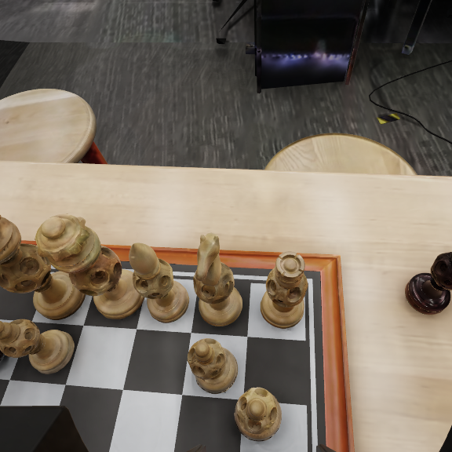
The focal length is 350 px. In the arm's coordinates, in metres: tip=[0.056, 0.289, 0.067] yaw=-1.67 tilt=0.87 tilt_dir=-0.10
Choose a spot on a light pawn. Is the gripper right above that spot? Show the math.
Light pawn: at (266, 418)
Where the gripper would land: (260, 450)
Error right in the image ≈ 0.004 m
Error up in the image ≈ 0.014 m
Image right, in the arm's axes = (cos(yaw), sin(yaw)) = (cos(-1.67), sin(-1.67)) = (-0.099, -0.995)
Image up, in the arm's axes = (-sin(yaw), cos(yaw)) = (0.995, -0.099)
Move = error right · image right + error up · image up = 0.004 · (-0.099, -0.995) + 0.014 · (0.995, -0.099) = (0.014, -0.005) m
Goal = tip + move = (0.056, 0.289) + (0.014, -0.005) = (0.070, 0.284) m
Distance to move = √(0.014² + (-0.005)²) = 0.015 m
Lined up (within 0.02 m)? 0.015 < 0.02, so yes
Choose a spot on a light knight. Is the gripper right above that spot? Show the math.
Light knight: at (209, 268)
Where the gripper would land: (260, 450)
Error right in the image ≈ -0.026 m
Error up in the image ≈ 0.086 m
Image right, in the arm's axes = (cos(yaw), sin(yaw)) = (cos(-1.67), sin(-1.67)) = (-0.099, -0.995)
Image up, in the arm's axes = (-sin(yaw), cos(yaw)) = (0.995, -0.099)
Move = error right · image right + error up · image up = -0.026 · (-0.099, -0.995) + 0.086 · (0.995, -0.099) = (0.088, 0.017) m
Goal = tip + move = (0.056, 0.289) + (0.088, 0.017) = (0.144, 0.306) m
Distance to move = √(0.088² + 0.017²) = 0.090 m
Lined up (within 0.02 m)? 0.090 ≥ 0.02, so no
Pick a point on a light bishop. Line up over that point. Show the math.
Light bishop: at (164, 289)
Where the gripper would land: (260, 450)
Error right in the image ≈ -0.055 m
Error up in the image ≈ 0.083 m
Image right, in the arm's axes = (cos(yaw), sin(yaw)) = (cos(-1.67), sin(-1.67)) = (-0.099, -0.995)
Image up, in the arm's axes = (-sin(yaw), cos(yaw)) = (0.995, -0.099)
Move = error right · image right + error up · image up = -0.055 · (-0.099, -0.995) + 0.083 · (0.995, -0.099) = (0.088, 0.047) m
Goal = tip + move = (0.056, 0.289) + (0.088, 0.047) = (0.144, 0.336) m
Distance to move = √(0.088² + 0.047²) = 0.100 m
Lined up before the move (within 0.02 m)? 0.100 ≥ 0.02, so no
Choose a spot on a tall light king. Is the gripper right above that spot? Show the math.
Tall light king: at (13, 275)
Where the gripper would land: (260, 450)
Error right in the image ≈ -0.142 m
Error up in the image ≈ 0.088 m
Image right, in the arm's axes = (cos(yaw), sin(yaw)) = (cos(-1.67), sin(-1.67)) = (-0.099, -0.995)
Image up, in the arm's axes = (-sin(yaw), cos(yaw)) = (0.995, -0.099)
Move = error right · image right + error up · image up = -0.142 · (-0.099, -0.995) + 0.088 · (0.995, -0.099) = (0.102, 0.133) m
Goal = tip + move = (0.056, 0.289) + (0.102, 0.133) = (0.158, 0.422) m
Distance to move = √(0.102² + 0.133²) = 0.168 m
Lined up (within 0.02 m)? 0.168 ≥ 0.02, so no
